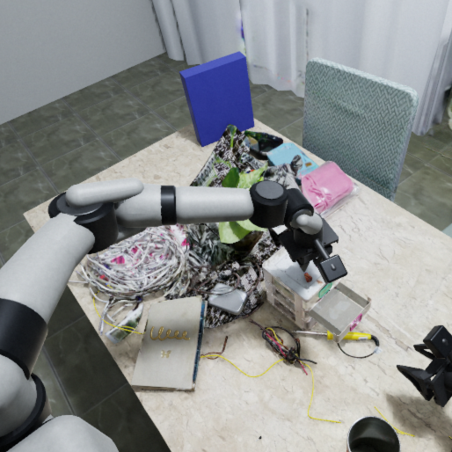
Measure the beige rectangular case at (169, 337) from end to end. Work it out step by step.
Real size ≈ 21.3 cm
Edge pixels: (163, 390), (175, 299)
Apparent size = √((175 - 163)² + (390 - 299)²) = 92 px
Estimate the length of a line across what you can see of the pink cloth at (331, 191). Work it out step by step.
Real size ≈ 14.4 cm
Edge pixels: (315, 169), (342, 206)
Apparent size = √((342 - 315)² + (206 - 169)²) = 46 px
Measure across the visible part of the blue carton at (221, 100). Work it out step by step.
Real size ≈ 22.5 cm
Edge pixels: (211, 60), (228, 124)
Apparent size = √((228 - 211)² + (124 - 60)²) = 66 px
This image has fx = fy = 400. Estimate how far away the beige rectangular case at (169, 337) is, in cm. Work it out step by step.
Depth = focal length · real size / apparent size = 400 · 21.3 / 92 = 92.6 cm
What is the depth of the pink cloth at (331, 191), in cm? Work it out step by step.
Depth = focal length · real size / apparent size = 400 · 14.4 / 46 = 125.2 cm
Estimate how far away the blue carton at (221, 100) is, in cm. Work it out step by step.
Depth = focal length · real size / apparent size = 400 · 22.5 / 66 = 136.4 cm
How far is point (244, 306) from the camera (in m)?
1.033
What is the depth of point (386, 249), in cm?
111.1
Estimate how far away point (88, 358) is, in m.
1.779
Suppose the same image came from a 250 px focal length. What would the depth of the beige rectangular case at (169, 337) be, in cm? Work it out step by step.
Depth = focal length · real size / apparent size = 250 · 21.3 / 92 = 57.9 cm
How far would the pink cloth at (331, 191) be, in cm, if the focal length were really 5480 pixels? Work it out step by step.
Depth = focal length · real size / apparent size = 5480 · 14.4 / 46 = 1715.5 cm
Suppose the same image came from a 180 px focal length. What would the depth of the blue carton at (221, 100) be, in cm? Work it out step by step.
Depth = focal length · real size / apparent size = 180 · 22.5 / 66 = 61.4 cm
